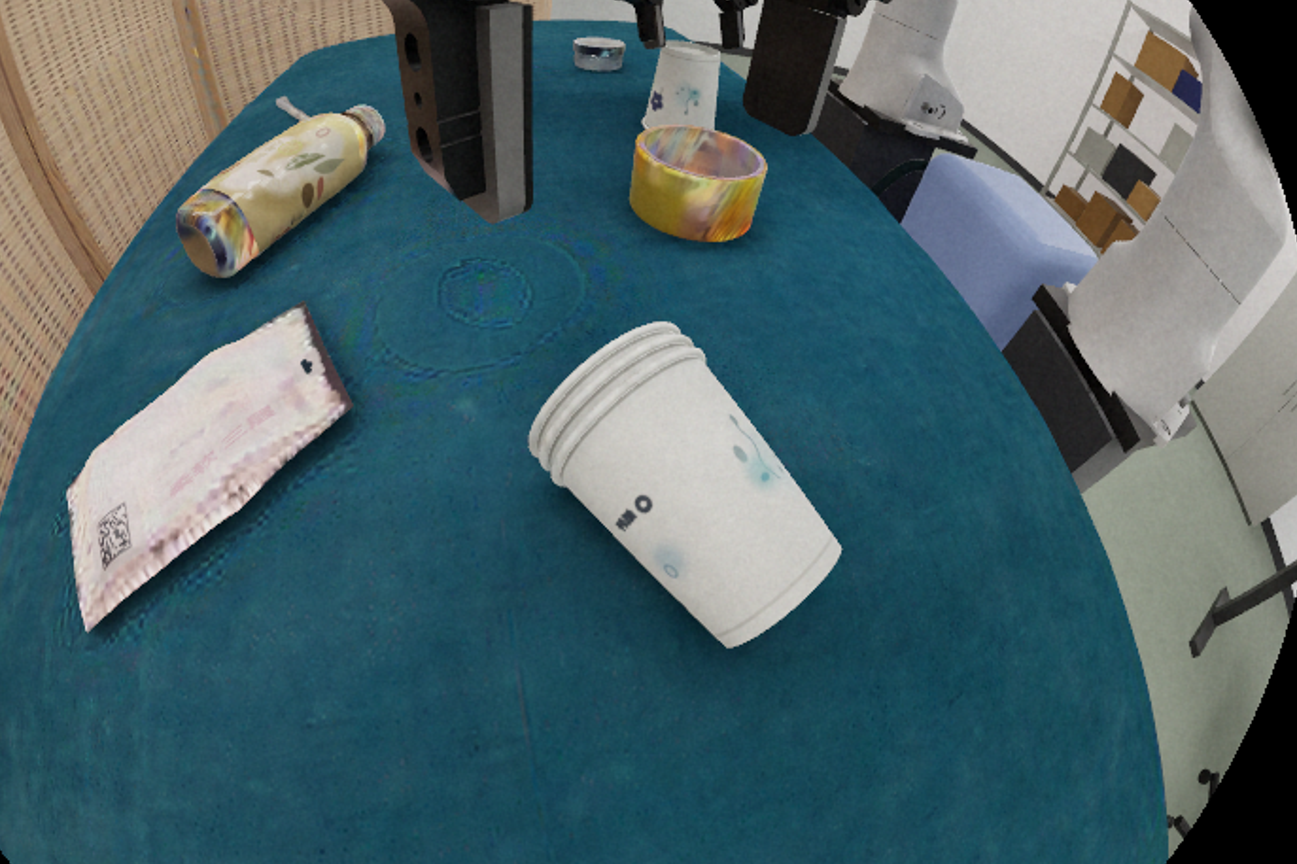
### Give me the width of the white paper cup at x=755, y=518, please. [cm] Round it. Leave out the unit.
6

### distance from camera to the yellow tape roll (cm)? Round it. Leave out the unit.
28

